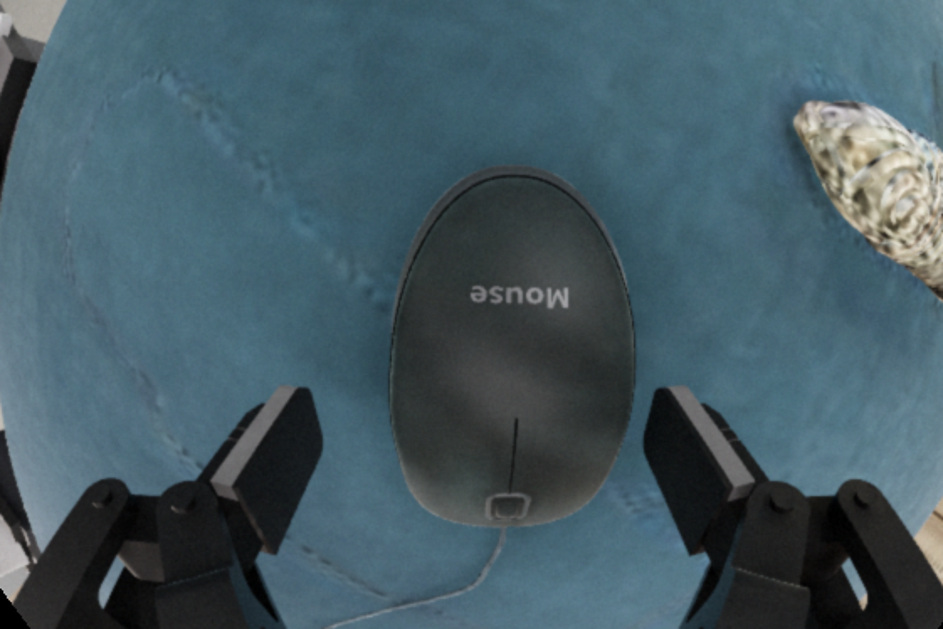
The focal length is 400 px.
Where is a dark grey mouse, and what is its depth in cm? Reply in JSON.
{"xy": [518, 350], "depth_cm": 7.9}
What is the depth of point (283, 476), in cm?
7.0
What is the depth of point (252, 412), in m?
0.080
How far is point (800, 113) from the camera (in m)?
0.095
